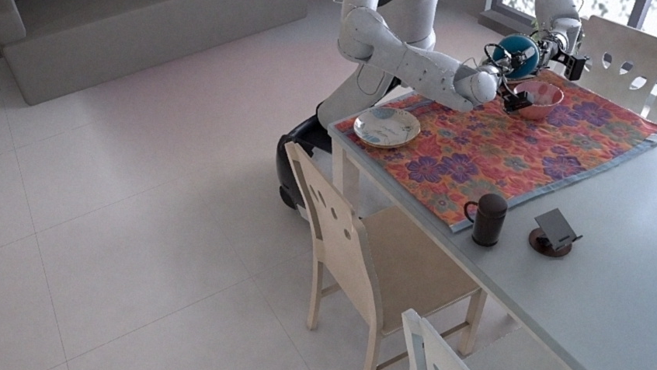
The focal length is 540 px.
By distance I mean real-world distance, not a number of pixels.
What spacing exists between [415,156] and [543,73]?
0.641 m

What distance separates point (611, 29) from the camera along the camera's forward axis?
1896 millimetres

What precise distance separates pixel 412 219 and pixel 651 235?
0.571 metres

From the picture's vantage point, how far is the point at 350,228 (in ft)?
4.398

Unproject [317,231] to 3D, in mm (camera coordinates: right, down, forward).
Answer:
(-40, 150, 1746)

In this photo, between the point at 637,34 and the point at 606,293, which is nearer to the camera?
the point at 606,293

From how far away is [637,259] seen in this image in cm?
136.2

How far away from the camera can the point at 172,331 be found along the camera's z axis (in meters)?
2.092

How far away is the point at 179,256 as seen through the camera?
2.383 meters

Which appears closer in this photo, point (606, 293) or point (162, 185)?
point (606, 293)

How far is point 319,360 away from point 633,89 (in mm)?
1397

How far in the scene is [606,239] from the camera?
4.621 ft

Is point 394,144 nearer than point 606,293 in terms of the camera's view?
No

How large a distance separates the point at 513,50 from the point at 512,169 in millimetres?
327

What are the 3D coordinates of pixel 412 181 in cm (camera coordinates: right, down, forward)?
(23.4, -0.8, 157.4)

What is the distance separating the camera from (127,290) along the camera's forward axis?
7.369 ft

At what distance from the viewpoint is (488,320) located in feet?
6.964
